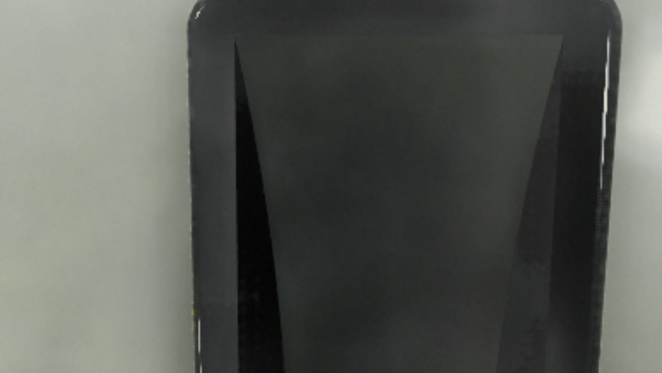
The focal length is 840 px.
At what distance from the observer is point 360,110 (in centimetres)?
9.4

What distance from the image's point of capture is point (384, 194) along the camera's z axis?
95mm

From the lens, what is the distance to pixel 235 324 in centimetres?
10.0

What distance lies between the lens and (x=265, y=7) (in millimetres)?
94

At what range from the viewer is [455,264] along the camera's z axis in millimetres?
95

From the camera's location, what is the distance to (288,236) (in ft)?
0.32

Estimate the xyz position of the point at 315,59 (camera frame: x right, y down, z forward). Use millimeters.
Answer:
(-2, -14, 94)

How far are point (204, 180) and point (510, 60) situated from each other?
37 millimetres

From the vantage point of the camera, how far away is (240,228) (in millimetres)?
98

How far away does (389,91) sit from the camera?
0.305 feet

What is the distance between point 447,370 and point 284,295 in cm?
2.1

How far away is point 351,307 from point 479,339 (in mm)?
15

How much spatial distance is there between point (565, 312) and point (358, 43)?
37mm

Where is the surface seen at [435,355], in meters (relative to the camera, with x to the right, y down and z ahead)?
(0.012, 0.020, 0.097)

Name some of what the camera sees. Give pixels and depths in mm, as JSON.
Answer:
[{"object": "black duster", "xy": [401, 266], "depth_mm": 96}]
